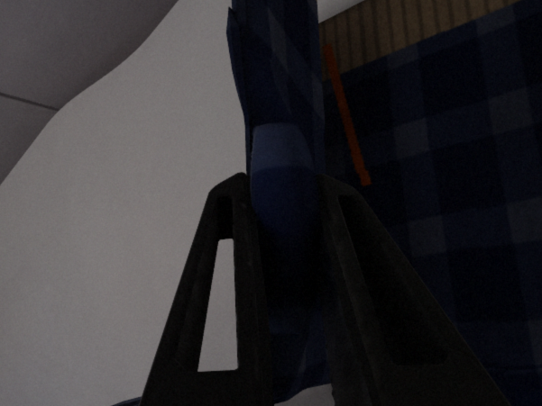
point (417, 314) depth from viewpoint	9.0 cm
point (477, 82) camera range	21.8 cm
point (70, 402) camera distance	39.5 cm
point-to-point distance point (491, 394)–point (70, 402)	38.0 cm
